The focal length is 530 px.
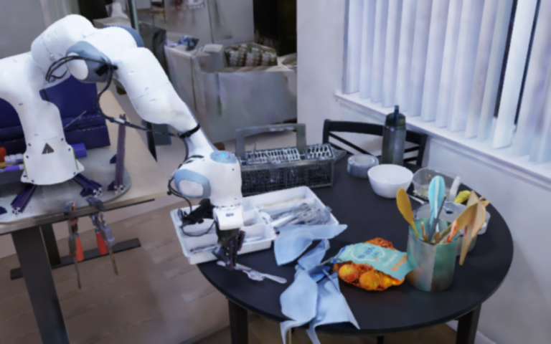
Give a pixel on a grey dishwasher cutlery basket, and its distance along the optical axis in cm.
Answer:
[305,152], 197.2 cm

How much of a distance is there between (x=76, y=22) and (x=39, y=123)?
1.213 ft

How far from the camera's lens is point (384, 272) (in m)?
1.441

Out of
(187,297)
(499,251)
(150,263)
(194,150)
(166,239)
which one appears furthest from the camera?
(166,239)

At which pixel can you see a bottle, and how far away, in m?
(397, 137), 1.984 m

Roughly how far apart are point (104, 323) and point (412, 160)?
1.558 m

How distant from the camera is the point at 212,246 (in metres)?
1.647

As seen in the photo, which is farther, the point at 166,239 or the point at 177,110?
the point at 166,239

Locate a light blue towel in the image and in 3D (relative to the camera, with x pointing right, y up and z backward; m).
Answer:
(329,299), at (0.143, -0.337, -1.393)

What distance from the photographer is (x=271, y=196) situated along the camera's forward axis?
188.7 cm

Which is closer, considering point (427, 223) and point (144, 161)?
point (427, 223)

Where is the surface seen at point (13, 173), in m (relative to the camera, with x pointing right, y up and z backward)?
(-0.845, -0.003, -1.700)

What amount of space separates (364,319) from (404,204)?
0.335 m

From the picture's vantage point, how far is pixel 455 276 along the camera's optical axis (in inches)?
59.15

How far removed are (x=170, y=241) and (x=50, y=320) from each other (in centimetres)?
125.2

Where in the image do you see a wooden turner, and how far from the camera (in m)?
(465, 219), 1.394 m

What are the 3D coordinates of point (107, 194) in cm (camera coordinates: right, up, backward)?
(-53.1, -7.1, -166.1)

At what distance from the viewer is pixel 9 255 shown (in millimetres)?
2908

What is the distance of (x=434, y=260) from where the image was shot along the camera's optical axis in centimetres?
140.0

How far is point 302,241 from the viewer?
61.17 inches

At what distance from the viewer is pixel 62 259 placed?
2.835 metres
